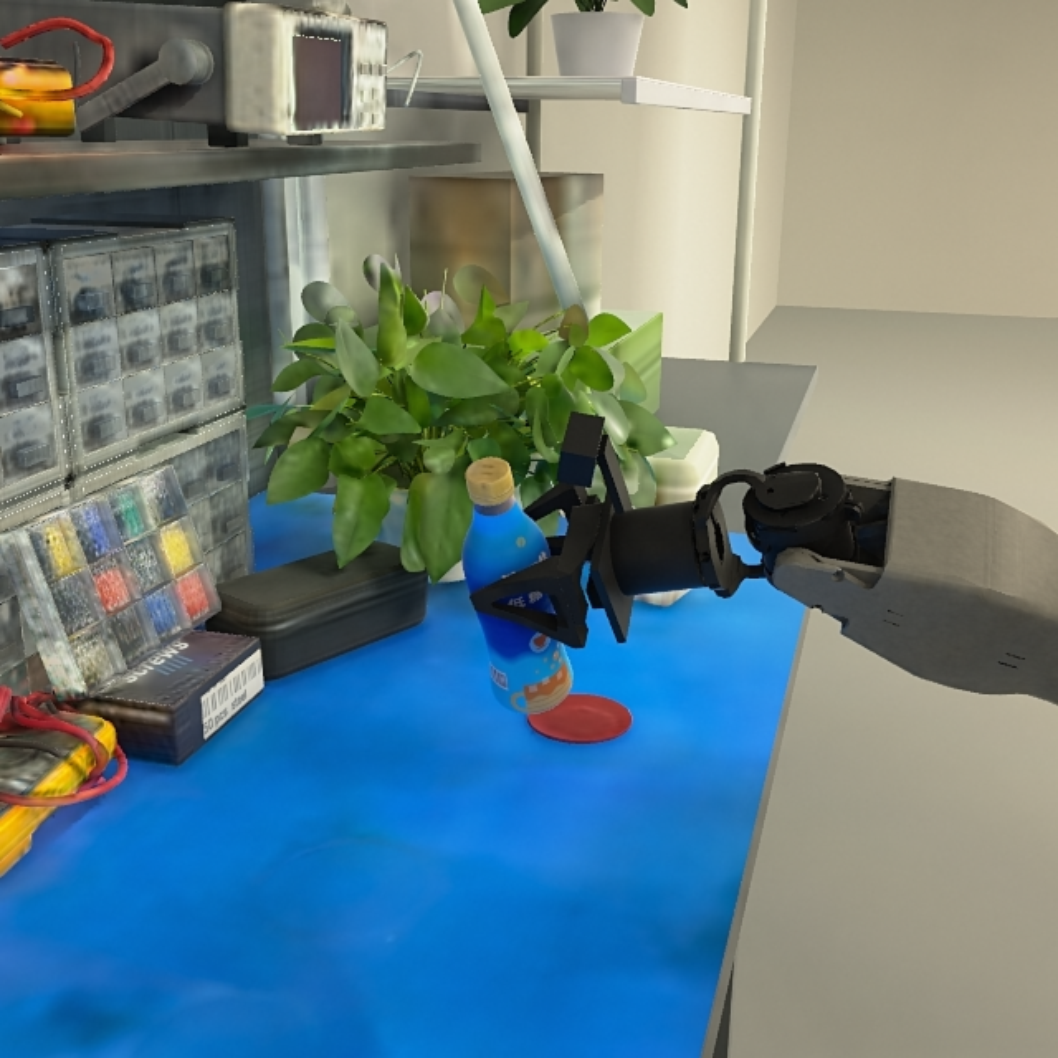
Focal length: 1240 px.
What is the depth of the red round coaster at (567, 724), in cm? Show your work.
True span ≈ 8.5 cm
Opposite edges: (527, 719), (631, 719)
Span in pixels = 631 - 527 = 104 px
Distance from the camera = focal length * true span / span in pixels = 1240 * 8.5 / 104 = 101.3 cm
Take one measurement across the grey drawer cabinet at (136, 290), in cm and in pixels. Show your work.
True span ≈ 20.6 cm
Opposite edges: (113, 213), (178, 431)
Span in pixels = sqrt((178 - 113)^2 + (431 - 213)^2) = 227 px
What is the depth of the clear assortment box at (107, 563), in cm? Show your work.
True span ≈ 13.8 cm
Opposite edges: (82, 497), (145, 661)
Span in pixels = sqrt((145 - 82)^2 + (661 - 497)^2) = 176 px
Distance from the camera = focal length * true span / span in pixels = 1240 * 13.8 / 176 = 97.2 cm
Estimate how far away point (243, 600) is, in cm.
108.0
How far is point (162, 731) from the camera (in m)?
0.94
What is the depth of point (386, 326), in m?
1.22
